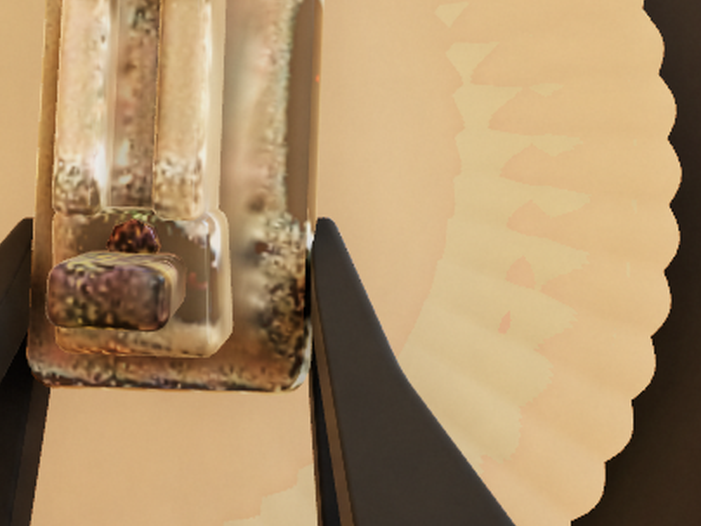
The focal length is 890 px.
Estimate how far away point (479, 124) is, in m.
0.151
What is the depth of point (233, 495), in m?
0.148
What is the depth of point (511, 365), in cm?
14.3
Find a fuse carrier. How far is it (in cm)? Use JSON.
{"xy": [165, 35], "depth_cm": 10.2}
